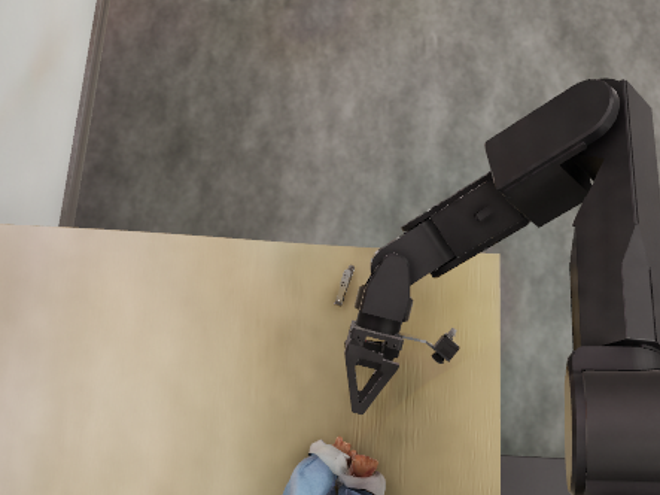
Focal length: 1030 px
The distance between the lens and the surface at (11, 448) is 1.36 meters.
The distance from the camera to the surface at (417, 32) is 2.43 meters.
The z-distance from the camera to the surface at (549, 108) is 1.17 meters.
From where the picture was taken, the surface at (178, 42) is about 2.41 meters away.
Seen from the camera, the surface at (175, 219) lies at a depth of 2.27 meters.
Measured in 3D, the distance from the surface at (175, 219) to the surface at (160, 76) is 0.35 meters.
